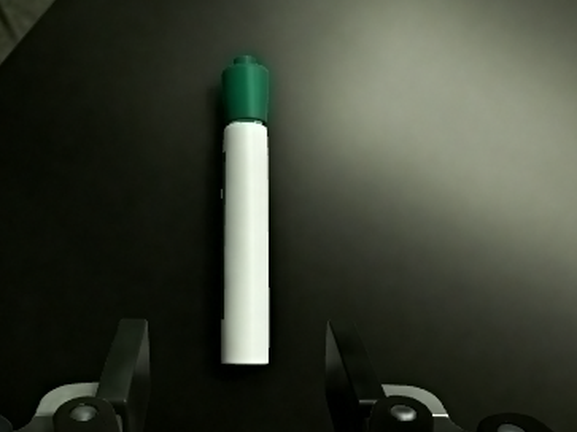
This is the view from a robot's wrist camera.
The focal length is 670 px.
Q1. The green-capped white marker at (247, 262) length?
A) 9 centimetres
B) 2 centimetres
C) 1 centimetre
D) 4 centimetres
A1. A

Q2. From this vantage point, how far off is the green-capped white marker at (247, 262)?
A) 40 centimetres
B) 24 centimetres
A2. B

